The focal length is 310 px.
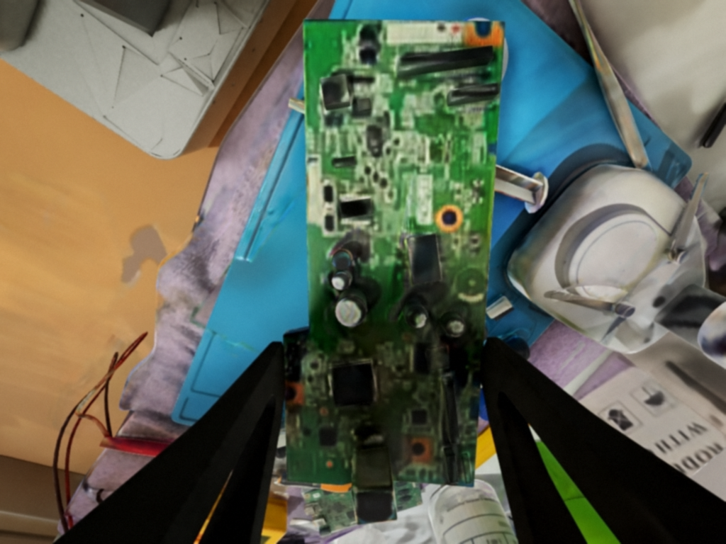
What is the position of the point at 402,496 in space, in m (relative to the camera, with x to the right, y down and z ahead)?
(0.040, 0.231, 0.315)

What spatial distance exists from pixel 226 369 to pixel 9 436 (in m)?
1.72

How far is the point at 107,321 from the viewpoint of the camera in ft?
3.41

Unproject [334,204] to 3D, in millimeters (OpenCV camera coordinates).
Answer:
(-8, -20, 90)

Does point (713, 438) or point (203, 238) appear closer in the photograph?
point (203, 238)

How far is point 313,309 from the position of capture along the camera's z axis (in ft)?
0.31

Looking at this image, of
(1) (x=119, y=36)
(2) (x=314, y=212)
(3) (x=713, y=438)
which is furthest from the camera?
(1) (x=119, y=36)

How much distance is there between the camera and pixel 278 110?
0.15 metres

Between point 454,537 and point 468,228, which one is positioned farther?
point 454,537

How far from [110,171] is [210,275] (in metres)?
0.93

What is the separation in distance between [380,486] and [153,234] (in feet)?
3.53

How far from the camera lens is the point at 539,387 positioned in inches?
2.64

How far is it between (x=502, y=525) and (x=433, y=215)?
35.6 centimetres

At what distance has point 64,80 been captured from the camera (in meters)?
0.55

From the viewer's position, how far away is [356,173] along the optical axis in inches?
3.48

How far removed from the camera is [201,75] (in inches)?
22.68

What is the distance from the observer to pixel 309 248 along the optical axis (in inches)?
3.60
